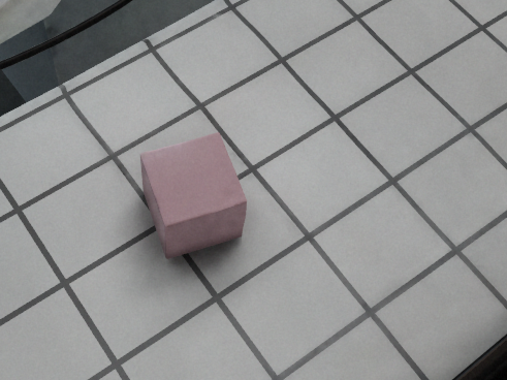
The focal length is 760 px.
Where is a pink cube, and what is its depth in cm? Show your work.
Location: (181, 212)
Opposite edges: (178, 143), (210, 245)
Apparent size = √((210 − 178)² + (245 − 143)²) = 107 px
Real size ≈ 4.5 cm
Depth = focal length × real size ÷ apparent size = 760 × 4.5 ÷ 107 = 32.0 cm
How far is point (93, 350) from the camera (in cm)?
29.9
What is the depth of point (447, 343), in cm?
30.3
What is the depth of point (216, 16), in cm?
38.3
